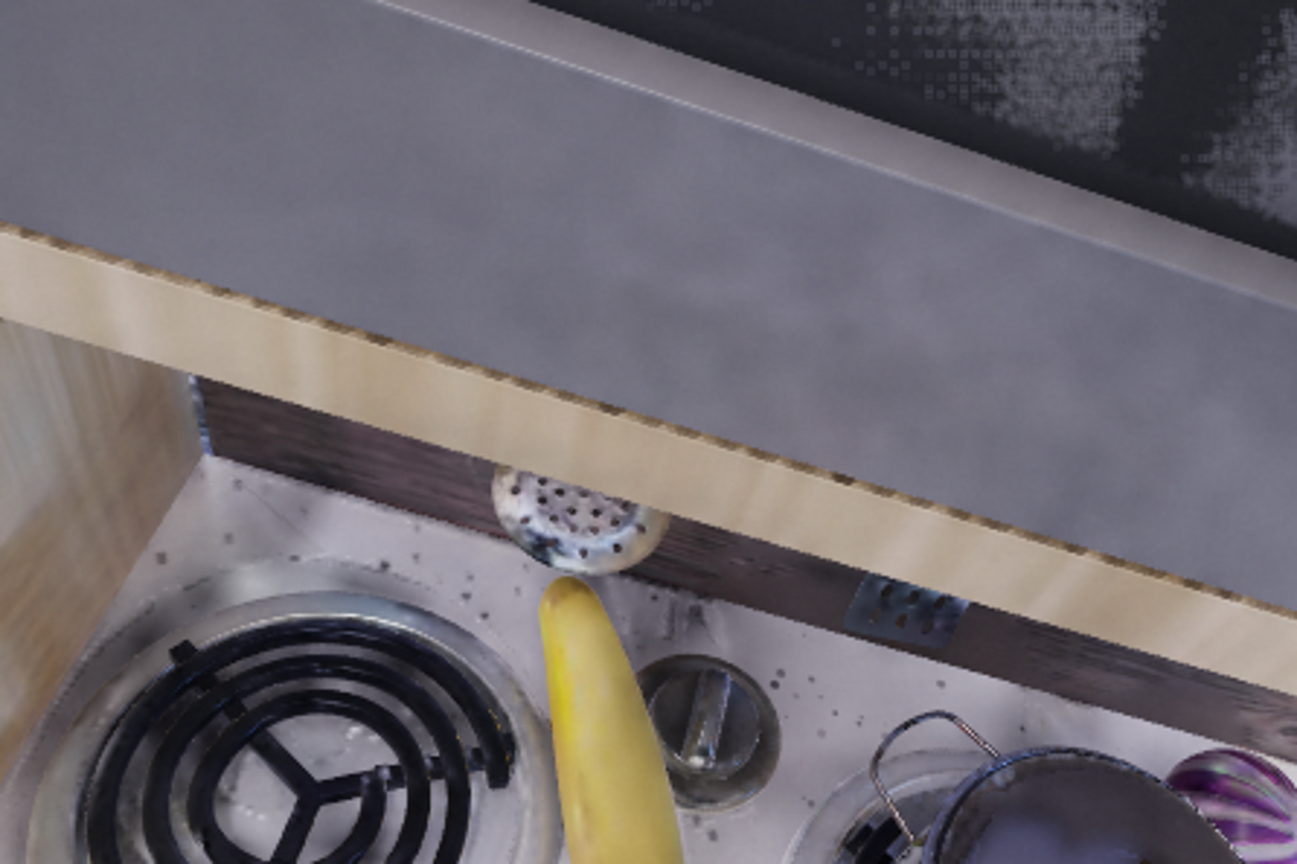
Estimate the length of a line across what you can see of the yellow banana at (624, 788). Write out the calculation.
Actual size: about 3.0 cm
Opposite edges: (561, 799), (668, 782)
Size in pixels = sqrt((668 - 561)^2 + (799 - 782)^2) = 108 px
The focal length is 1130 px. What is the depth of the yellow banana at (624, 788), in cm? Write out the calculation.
Depth = focal length * actual size / size in pixels = 1130 * 3.0 / 108 = 31.4 cm
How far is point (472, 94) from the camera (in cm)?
8.1
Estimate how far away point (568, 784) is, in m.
0.31
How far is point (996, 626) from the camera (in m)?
0.38
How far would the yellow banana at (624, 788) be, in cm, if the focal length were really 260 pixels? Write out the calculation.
Depth = focal length * actual size / size in pixels = 260 * 3.0 / 108 = 7.2 cm
